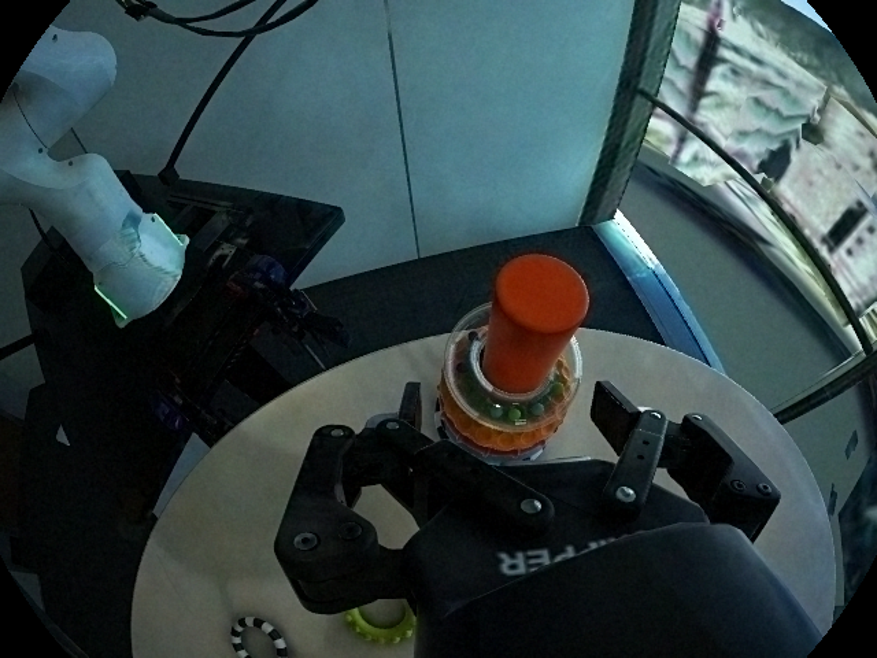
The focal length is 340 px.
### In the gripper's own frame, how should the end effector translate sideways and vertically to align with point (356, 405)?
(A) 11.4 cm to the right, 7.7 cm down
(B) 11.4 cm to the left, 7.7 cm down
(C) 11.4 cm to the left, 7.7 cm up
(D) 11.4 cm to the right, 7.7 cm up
B

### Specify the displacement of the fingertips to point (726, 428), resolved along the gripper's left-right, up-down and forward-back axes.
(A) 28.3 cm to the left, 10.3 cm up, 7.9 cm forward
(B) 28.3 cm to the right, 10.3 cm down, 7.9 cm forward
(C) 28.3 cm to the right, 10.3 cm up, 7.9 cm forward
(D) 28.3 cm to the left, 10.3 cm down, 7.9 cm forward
B

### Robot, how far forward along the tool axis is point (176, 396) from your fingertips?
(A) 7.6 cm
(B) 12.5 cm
B

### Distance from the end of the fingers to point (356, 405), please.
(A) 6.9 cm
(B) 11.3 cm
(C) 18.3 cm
C

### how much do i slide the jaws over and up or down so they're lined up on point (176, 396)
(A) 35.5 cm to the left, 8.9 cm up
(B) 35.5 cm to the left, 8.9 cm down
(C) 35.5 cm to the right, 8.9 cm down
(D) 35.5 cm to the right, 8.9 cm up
B

